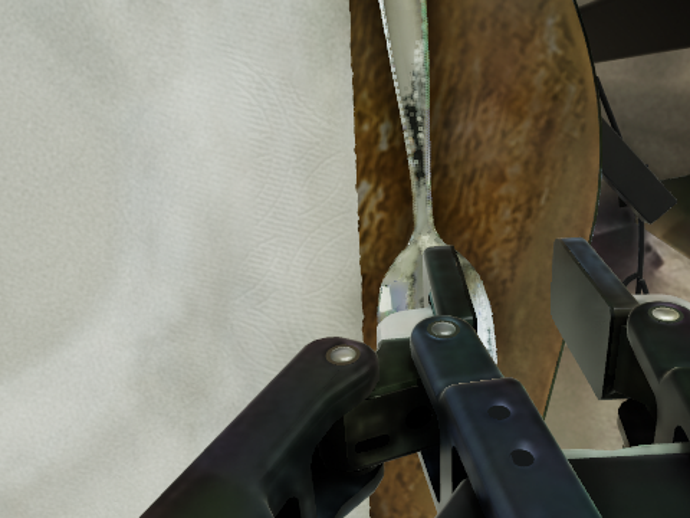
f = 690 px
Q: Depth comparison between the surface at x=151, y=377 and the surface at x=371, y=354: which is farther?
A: surface at x=151, y=377
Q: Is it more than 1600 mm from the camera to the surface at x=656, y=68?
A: No.
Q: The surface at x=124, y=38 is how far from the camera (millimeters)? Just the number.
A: 215
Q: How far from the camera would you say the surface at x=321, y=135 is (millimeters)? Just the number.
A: 224
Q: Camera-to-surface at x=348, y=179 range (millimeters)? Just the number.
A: 230
